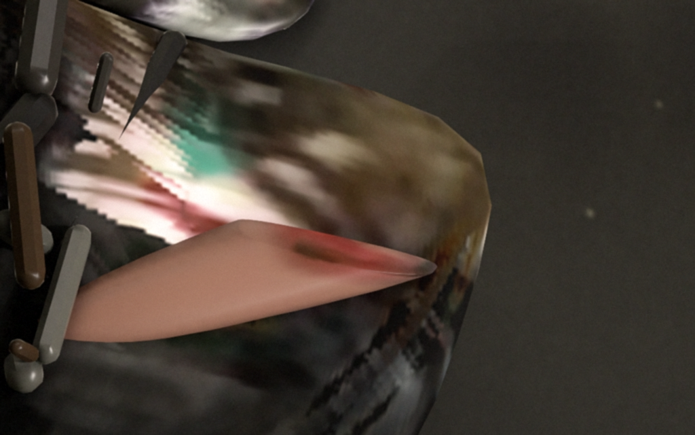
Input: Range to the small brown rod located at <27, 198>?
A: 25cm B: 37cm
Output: B
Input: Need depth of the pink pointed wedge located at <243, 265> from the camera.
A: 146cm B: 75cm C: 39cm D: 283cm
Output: C
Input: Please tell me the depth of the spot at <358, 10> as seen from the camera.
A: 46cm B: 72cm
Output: A
